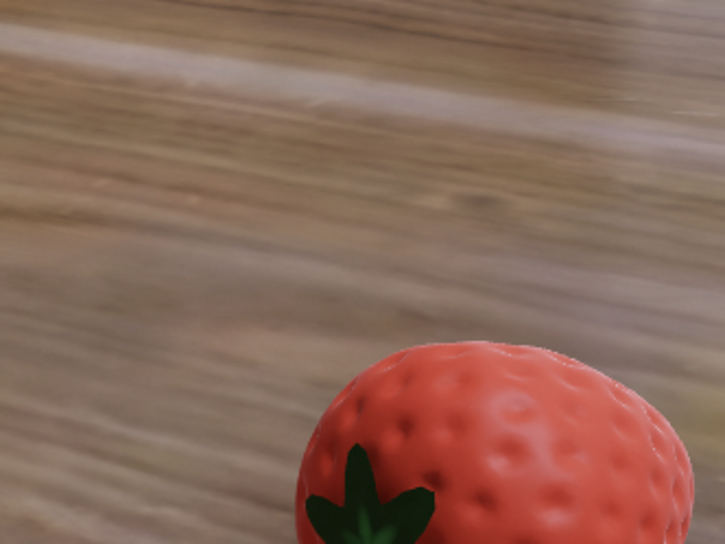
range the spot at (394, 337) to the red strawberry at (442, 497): 8.9 cm.
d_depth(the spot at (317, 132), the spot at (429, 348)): 13.5 cm.
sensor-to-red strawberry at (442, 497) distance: 19.1 cm.
